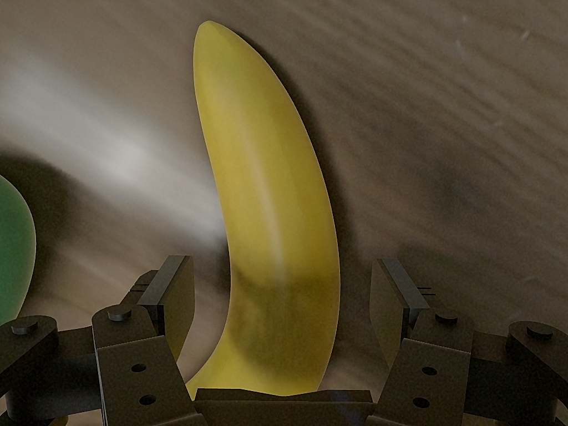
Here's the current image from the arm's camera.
Find out if the point at [470, 389] is farther than 7 cm from the camera Answer: yes
what is distance of the point at [385, 305] to the camera Answer: The camera is 13.4 cm from the point at [385, 305].
From the camera, how far is the point at [526, 161]? Answer: Its depth is about 17.6 cm.
please estimate depth for the yellow banana at [254, 175] Answer: It's 14.2 cm away.
Is the point at [0, 363] more in the foreground than the point at [150, 150]? Answer: yes
Depth reading at the point at [427, 32]? Answer: Depth: 16.8 cm.
Is distance camera to the point at [486, 186] smaller than 7.8 cm? Answer: no
